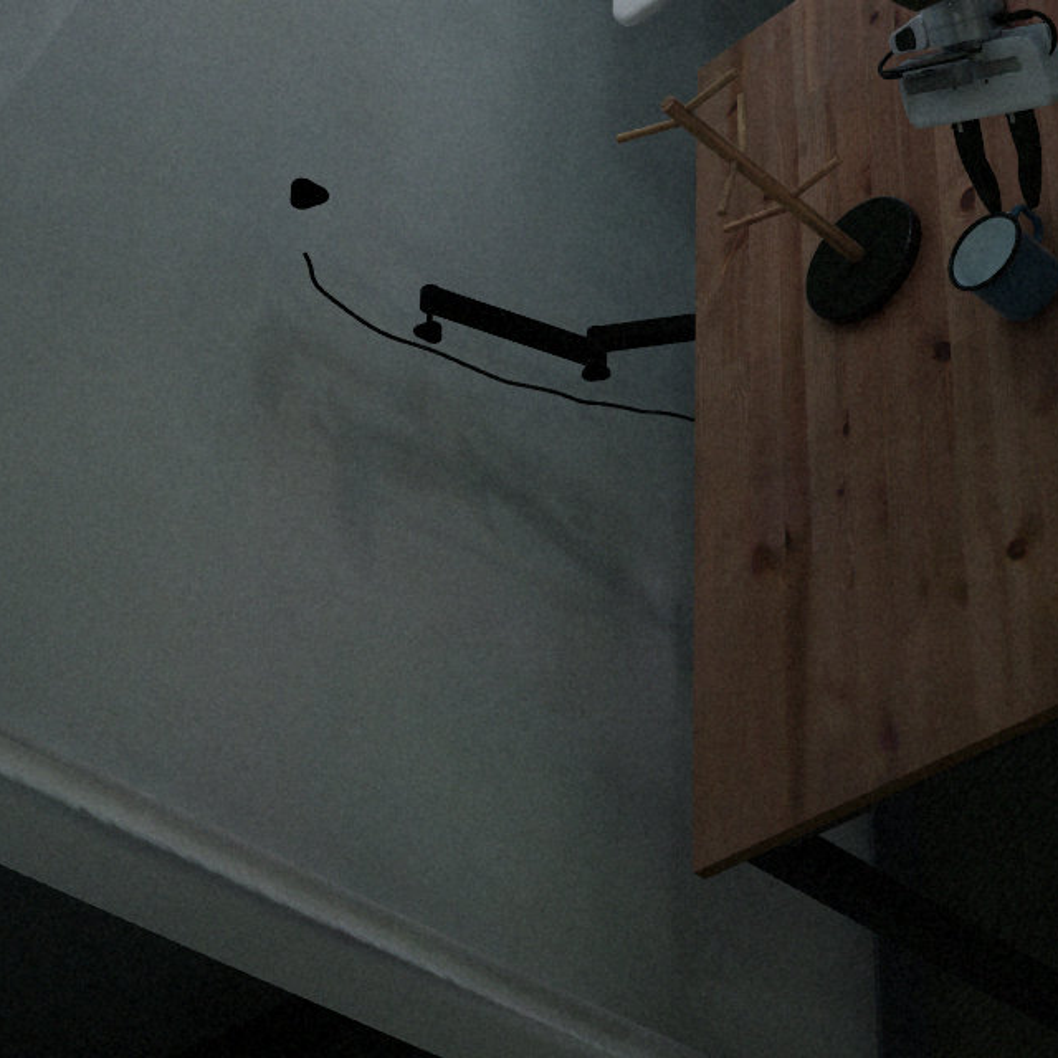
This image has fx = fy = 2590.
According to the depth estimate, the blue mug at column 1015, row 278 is 2.58 m from the camera.
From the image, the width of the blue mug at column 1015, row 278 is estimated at 0.11 m.
